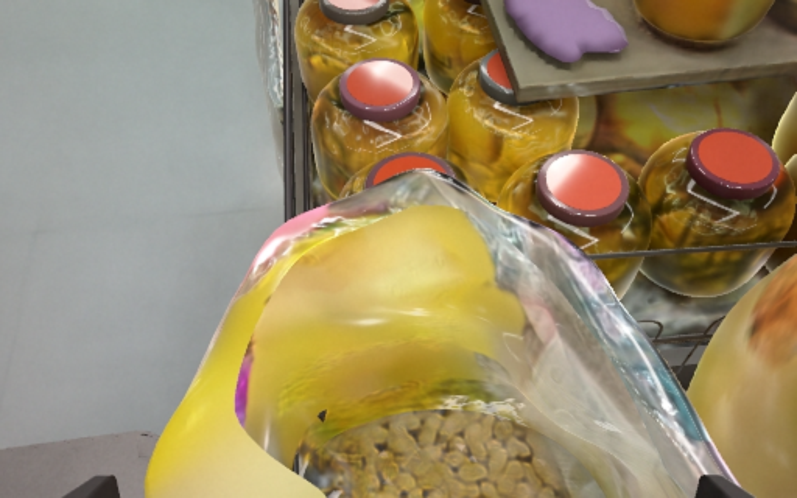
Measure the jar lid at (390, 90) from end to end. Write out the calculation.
Real size ≈ 7.1 cm
Edges: (339, 90), (419, 90)
Size in pixels = 419 - 339 = 80 px
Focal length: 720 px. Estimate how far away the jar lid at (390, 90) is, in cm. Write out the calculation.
Distance from the camera = focal length * real size / size in pixels = 720 * 7.1 / 80 = 63.9 cm
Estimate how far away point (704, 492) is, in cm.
10.6
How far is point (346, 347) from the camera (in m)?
0.424
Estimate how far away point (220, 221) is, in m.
1.595
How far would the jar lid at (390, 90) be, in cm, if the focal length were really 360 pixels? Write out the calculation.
Distance from the camera = focal length * real size / size in pixels = 360 * 7.1 / 80 = 31.9 cm
